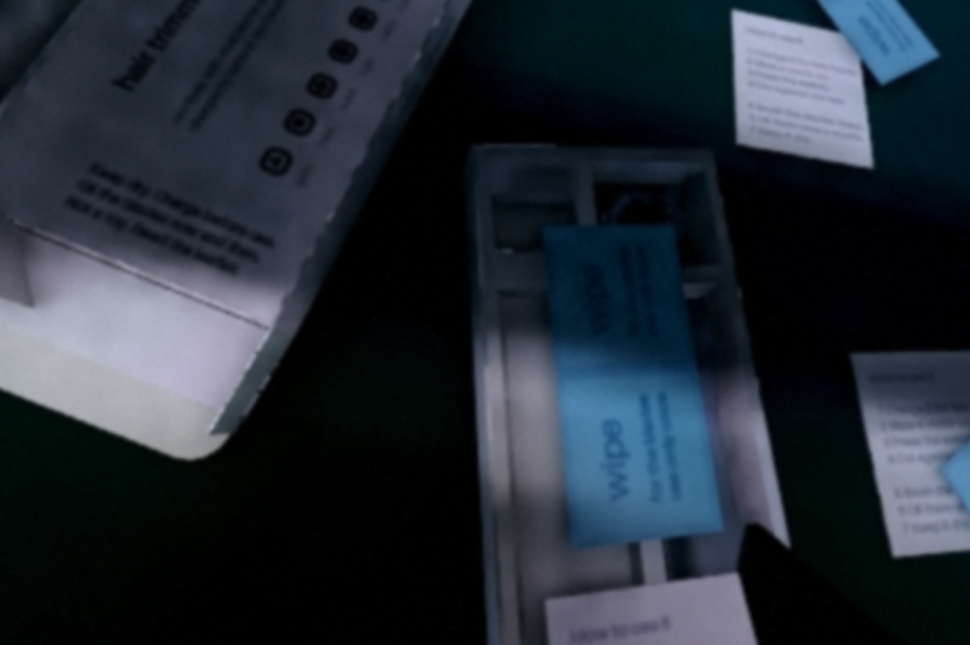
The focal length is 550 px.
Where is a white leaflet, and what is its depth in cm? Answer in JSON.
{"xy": [924, 519], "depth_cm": 21.6}
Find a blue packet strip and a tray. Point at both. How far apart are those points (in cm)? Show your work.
Blue packet strip: at (630, 474), depth ≈ 17.8 cm
Tray: at (510, 477), depth ≈ 17.4 cm
Gap across the image ≈ 3.9 cm
Depth gap = 17.8 - 17.4 = 0.4 cm
Distance = √(gap across the image² + depth gap²) = √(3.9² + 0.4²) = 3.9 cm
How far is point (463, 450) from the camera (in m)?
0.196
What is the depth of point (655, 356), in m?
0.193
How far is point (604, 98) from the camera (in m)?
0.251
